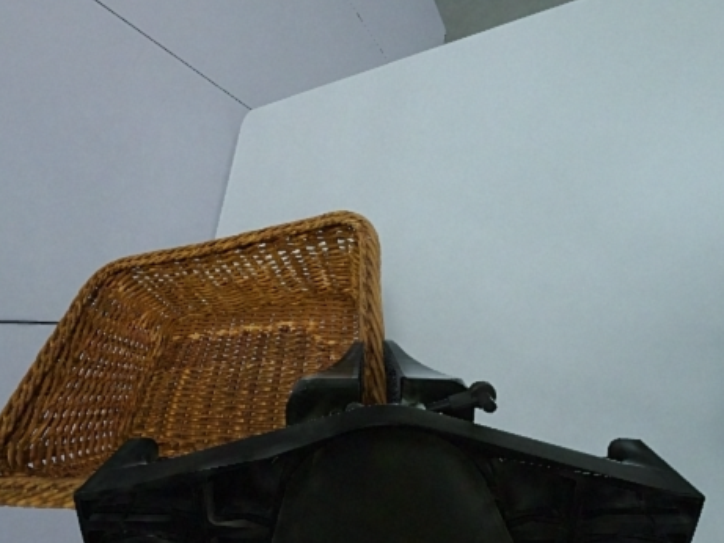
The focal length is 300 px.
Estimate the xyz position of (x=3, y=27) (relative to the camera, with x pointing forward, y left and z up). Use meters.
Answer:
(0.307, 0.381, 0.259)

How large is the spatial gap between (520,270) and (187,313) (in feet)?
1.09

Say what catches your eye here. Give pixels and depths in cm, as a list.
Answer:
- brown wicker basket (7, 479): 18.4 cm

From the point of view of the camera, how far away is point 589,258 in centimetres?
21.7

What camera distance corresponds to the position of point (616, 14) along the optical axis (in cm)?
23.1

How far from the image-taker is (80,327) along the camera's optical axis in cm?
26.3

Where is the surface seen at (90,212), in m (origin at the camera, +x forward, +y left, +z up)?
(0.381, 0.354, 0.077)

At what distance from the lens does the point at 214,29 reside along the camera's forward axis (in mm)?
477

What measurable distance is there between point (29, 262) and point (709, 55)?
0.65 meters

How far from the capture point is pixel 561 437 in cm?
21.0

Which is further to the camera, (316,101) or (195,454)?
(316,101)

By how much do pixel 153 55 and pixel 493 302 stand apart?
553mm

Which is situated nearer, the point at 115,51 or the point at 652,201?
the point at 652,201

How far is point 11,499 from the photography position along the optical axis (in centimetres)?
17.4

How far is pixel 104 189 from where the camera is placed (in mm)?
390

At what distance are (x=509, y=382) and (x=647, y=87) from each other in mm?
239

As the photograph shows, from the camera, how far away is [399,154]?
0.32 metres

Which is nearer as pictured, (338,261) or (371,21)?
(338,261)
